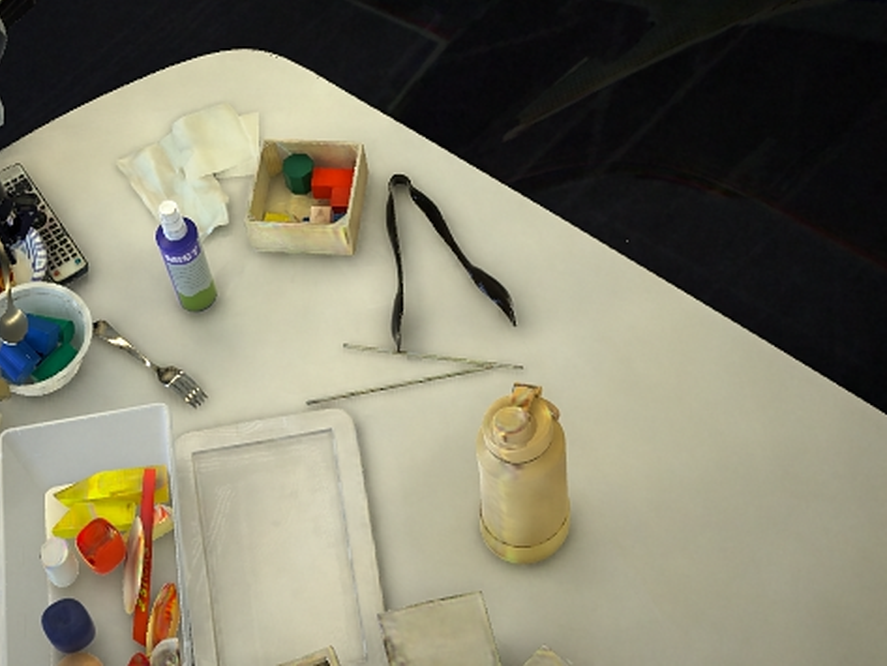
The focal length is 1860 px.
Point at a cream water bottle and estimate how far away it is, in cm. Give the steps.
Position in the image: (537, 488)
Edges: (482, 492), (568, 488)
Span in the image = √((568 - 482)² + (492 - 488)²) = 86 px
Actual span ≈ 9.1 cm
Distance = focal length · actual span / span in the image = 1860 · 9.1 / 86 = 196.8 cm
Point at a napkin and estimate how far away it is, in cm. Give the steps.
Position in the image: (216, 143)
Edges: (178, 147), (258, 136)
Span in the image = √((258 - 178)² + (147 - 136)²) = 81 px
Actual span ≈ 10.7 cm
Distance = focal length · actual span / span in the image = 1860 · 10.7 / 81 = 245.7 cm
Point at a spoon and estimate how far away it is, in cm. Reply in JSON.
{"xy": [17, 323], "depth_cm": 220.6}
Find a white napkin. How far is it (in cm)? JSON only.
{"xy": [156, 171], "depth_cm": 244.2}
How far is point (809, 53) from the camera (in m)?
3.337
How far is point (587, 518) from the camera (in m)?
2.075
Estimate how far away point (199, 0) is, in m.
3.639
